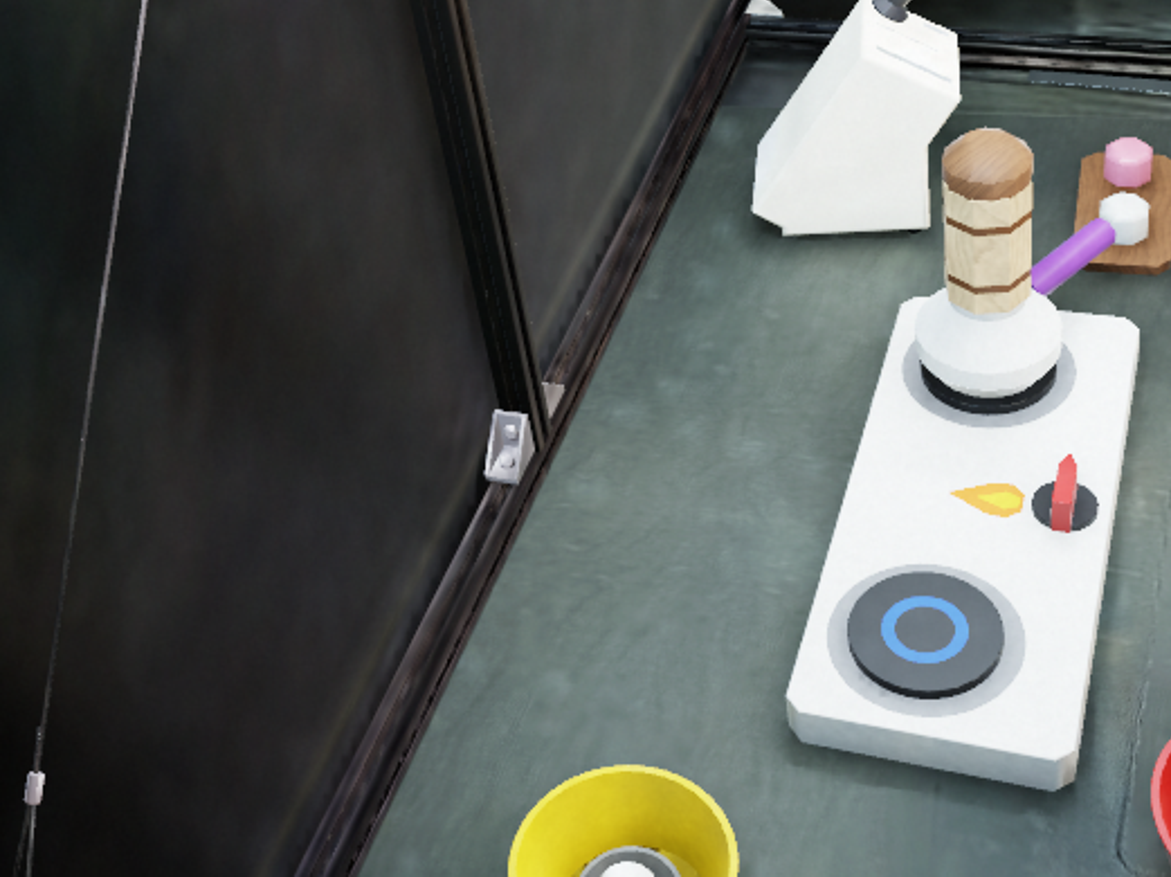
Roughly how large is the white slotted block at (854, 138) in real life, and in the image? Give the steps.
Actual size ≈ 13.9 cm
Edge pixels: (830, 233), (885, 18)
Apparent size = sqrt((885 - 830)^2 + (233 - 18)^2) = 222 px
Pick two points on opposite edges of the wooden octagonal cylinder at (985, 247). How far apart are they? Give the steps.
Actual size ≈ 4.3 cm
Edge pixels: (944, 247), (1031, 247)
Apparent size = 1031 - 944 = 87 px
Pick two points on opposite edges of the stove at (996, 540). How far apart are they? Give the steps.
Actual size ≈ 13.1 cm
Edge pixels: (838, 516), (1107, 557)
Apparent size = sqrt((1107 - 838)^2 + (557 - 516)^2) = 272 px
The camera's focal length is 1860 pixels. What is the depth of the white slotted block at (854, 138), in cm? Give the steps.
Distance from the camera = focal length * actual size / apparent size = 1860 * 13.9 / 222 = 116.5 cm
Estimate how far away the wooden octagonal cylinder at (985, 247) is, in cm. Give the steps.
Distance from the camera = focal length * actual size / apparent size = 1860 * 4.3 / 87 = 91.9 cm
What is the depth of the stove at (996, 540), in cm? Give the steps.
Distance from the camera = focal length * actual size / apparent size = 1860 * 13.1 / 272 = 89.6 cm
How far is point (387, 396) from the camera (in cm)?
90.0
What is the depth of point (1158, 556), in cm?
92.8
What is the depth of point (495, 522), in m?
0.996
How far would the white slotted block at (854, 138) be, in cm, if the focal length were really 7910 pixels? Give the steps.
Distance from the camera = focal length * actual size / apparent size = 7910 * 13.9 / 222 = 495.3 cm
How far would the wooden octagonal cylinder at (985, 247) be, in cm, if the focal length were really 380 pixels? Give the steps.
Distance from the camera = focal length * actual size / apparent size = 380 * 4.3 / 87 = 18.8 cm
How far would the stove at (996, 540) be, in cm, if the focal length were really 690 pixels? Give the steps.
Distance from the camera = focal length * actual size / apparent size = 690 * 13.1 / 272 = 33.2 cm
